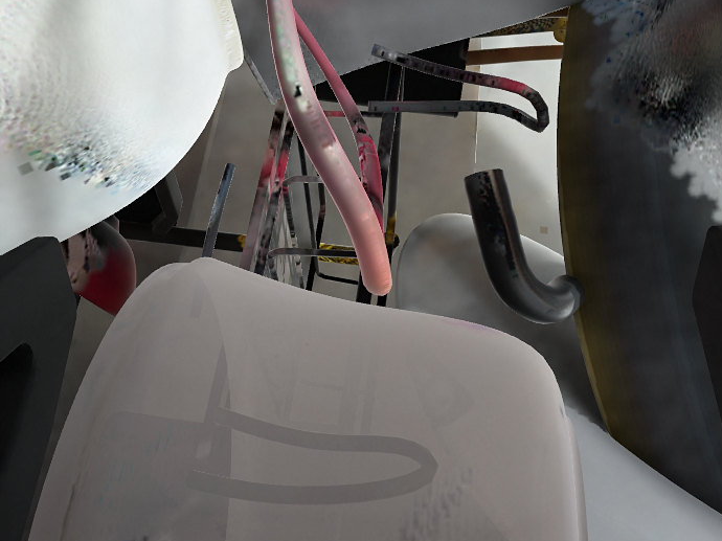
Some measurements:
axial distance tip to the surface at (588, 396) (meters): 0.098
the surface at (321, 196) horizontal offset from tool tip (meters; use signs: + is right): -0.036
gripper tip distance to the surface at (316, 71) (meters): 0.183
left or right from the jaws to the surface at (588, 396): right
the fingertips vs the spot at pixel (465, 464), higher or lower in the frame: higher
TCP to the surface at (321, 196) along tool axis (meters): 0.301
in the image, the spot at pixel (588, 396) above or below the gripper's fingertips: below
